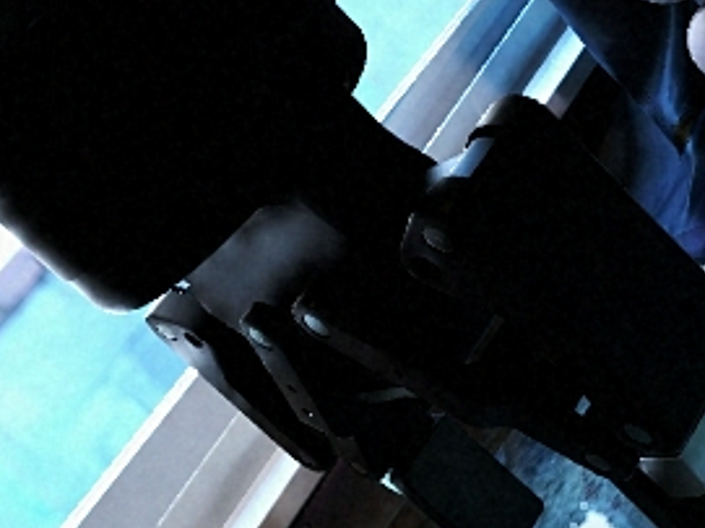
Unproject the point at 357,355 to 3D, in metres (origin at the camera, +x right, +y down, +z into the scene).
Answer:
(0.001, 0.017, 0.239)

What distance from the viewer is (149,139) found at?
210mm

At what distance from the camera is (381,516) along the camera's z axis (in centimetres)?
77.0

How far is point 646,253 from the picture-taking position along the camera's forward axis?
0.20m

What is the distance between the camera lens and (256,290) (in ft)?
0.86

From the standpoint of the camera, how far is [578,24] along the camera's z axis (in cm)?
79.5

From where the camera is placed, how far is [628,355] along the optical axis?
0.20m

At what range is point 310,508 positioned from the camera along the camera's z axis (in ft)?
2.45

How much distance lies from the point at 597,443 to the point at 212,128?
0.279 feet

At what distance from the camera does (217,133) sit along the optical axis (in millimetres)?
212

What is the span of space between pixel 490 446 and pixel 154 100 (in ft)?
1.86

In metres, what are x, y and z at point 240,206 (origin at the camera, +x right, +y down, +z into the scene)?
(-0.019, -0.010, 0.217)

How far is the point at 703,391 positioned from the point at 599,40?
621 millimetres

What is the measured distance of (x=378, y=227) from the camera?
0.712ft

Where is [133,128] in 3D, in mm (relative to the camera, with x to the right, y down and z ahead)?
(-36, -22, 210)
